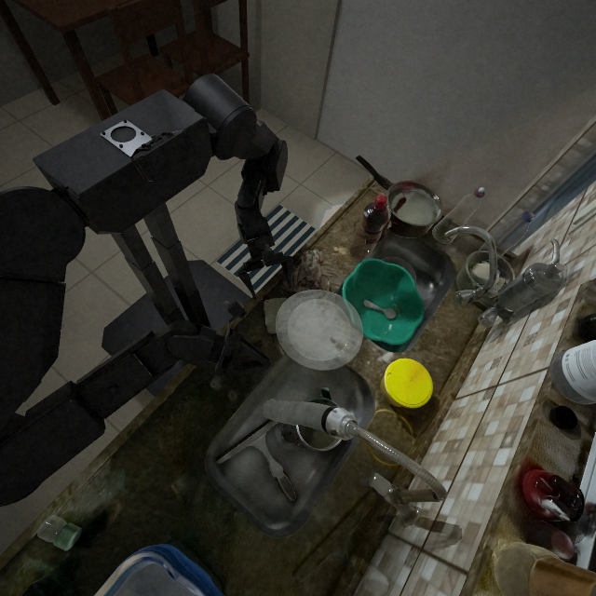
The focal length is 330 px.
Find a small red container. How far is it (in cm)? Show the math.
Position in the image: (548, 493)
Edge pixels: (543, 519), (559, 476)
Size in the image = sqrt((559 - 543)^2 + (519 - 476)^2) = 46 px
True size: about 5.6 cm
Depth = focal length * true size / size in the image = 330 * 5.6 / 46 = 40.2 cm
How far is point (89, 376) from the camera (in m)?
0.570
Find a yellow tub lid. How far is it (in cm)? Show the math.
Position in the image: (410, 391)
Edge pixels: (396, 360), (420, 406)
Size in the image = sqrt((420 - 396)^2 + (406 - 360)^2) = 52 px
True size: about 11.6 cm
Depth = focal length * true size / size in the image = 330 * 11.6 / 52 = 73.6 cm
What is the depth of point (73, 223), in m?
0.506
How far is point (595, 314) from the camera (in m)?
0.526
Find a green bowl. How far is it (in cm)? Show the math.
Position in the image: (410, 313)
Edge pixels: (363, 260), (407, 341)
Size in the image = sqrt((407 - 363)^2 + (341 - 260)^2) = 92 px
True size: about 27.5 cm
Depth = focal length * true size / size in the image = 330 * 27.5 / 92 = 98.6 cm
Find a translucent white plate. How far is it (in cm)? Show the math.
Position in the image: (331, 327)
Edge pixels: (275, 330), (362, 330)
Size in the image = 362 - 275 = 87 px
True size: about 23.0 cm
Depth = focal length * true size / size in the image = 330 * 23.0 / 87 = 87.2 cm
